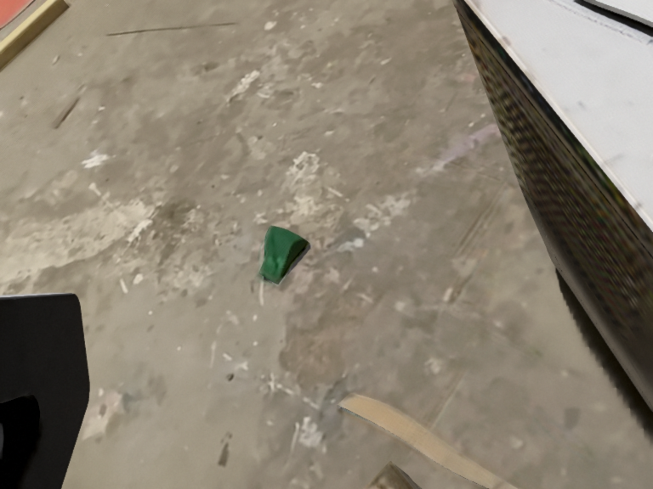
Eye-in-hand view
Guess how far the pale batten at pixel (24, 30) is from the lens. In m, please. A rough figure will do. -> approximately 1.15 m
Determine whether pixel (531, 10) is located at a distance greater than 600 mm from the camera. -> nope
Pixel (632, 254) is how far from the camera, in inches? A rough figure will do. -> approximately 12 in
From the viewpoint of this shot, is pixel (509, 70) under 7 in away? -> nope
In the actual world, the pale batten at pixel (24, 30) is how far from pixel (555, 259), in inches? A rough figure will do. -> approximately 38 in
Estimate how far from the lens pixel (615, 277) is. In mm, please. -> approximately 353 mm
